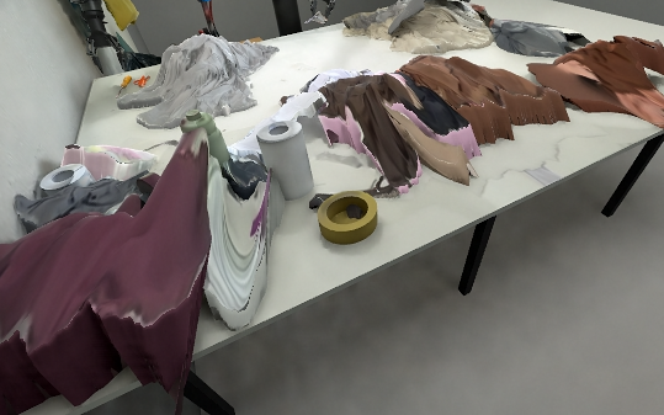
Depth of the maroon garment at 152,257 from the viewer? Report lengths in feet. No need to be exact. Just the number. 2
What distance separates the blue-grey garment at 513,35 from the camera? Report lengths in feet. No need to be exact. Just the number. 4
How far back from the lens is point 457,319? Report lengths in feet. No need to be exact. Just the number. 5
